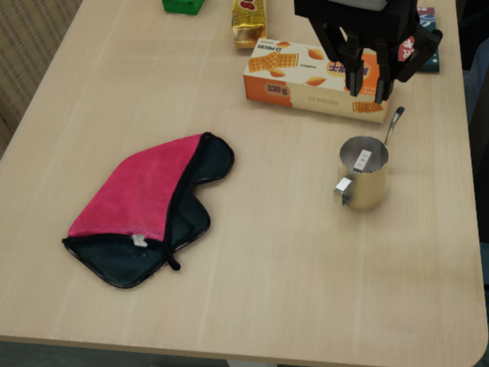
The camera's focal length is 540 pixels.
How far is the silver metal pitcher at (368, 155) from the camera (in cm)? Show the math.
True size ~ 6.6 cm
Endpoints: (340, 148), (388, 160)
Size in the image = sqrt((388 - 340)**2 + (160 - 148)**2) = 49 px
Distance from the camera = focal length * true size / size in the image = 540 * 6.6 / 49 = 72.7 cm
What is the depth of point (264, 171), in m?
0.784
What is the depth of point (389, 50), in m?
0.526
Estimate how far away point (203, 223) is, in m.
0.729
